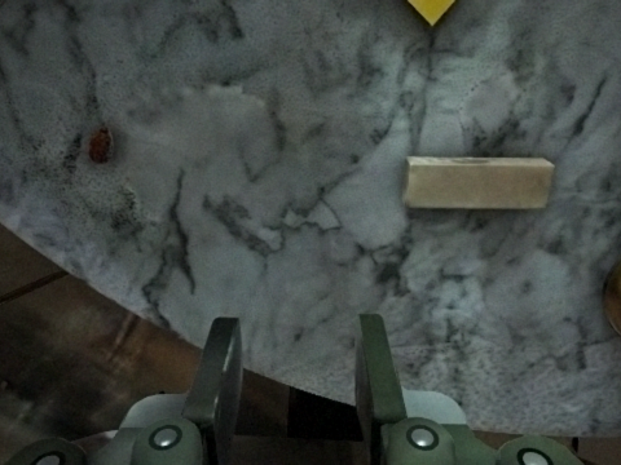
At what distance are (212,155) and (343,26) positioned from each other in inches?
3.77

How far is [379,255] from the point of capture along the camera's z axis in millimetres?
293

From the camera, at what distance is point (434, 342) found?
0.318 metres

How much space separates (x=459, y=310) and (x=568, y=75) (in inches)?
5.77

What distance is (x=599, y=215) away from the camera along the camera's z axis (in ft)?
0.923

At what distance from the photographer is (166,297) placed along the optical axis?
0.306 meters

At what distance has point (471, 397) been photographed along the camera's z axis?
0.336 meters

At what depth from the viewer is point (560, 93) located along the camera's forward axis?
10.02 inches

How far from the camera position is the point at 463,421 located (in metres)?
0.098

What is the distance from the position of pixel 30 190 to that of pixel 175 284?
9.7 centimetres

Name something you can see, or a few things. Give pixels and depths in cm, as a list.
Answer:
- almond (104, 146): 26.0 cm
- wooden block (441, 191): 26.1 cm

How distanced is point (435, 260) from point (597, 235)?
9.4cm

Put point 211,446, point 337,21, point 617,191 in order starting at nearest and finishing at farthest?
point 211,446
point 337,21
point 617,191

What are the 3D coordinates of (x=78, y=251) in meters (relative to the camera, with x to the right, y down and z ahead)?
(-0.139, 0.011, 0.294)

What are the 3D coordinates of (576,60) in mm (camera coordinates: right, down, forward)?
(134, -87, 248)

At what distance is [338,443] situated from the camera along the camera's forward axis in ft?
1.664

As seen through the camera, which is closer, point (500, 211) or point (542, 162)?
point (542, 162)

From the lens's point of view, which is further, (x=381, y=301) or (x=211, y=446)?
(x=381, y=301)
